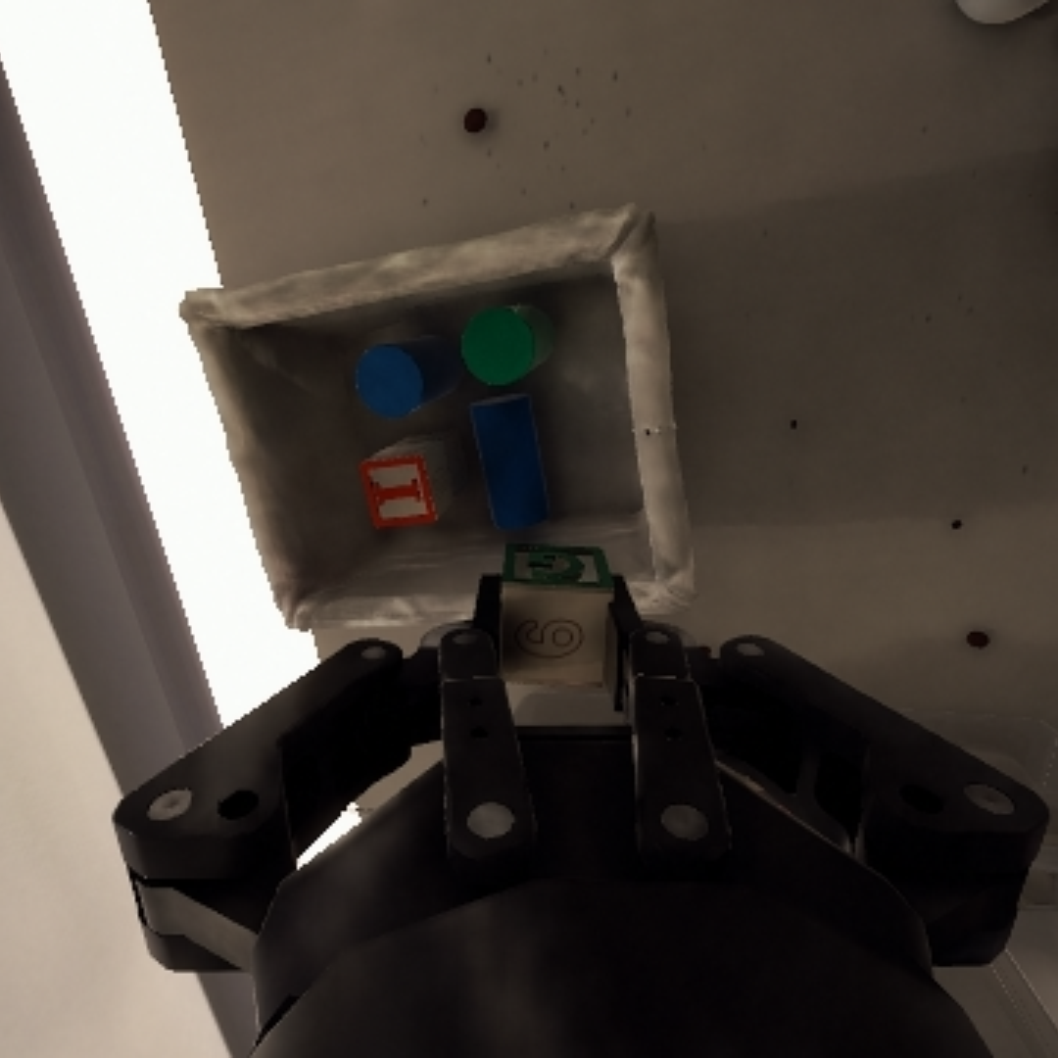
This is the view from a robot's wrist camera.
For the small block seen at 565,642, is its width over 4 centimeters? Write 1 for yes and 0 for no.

0

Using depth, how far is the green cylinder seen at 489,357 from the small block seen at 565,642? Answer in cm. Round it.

12 centimeters.

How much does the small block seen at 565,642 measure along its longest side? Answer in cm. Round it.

4 centimeters.

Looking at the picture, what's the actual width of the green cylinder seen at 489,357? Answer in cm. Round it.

3 centimeters.

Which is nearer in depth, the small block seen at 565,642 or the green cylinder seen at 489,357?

The small block.

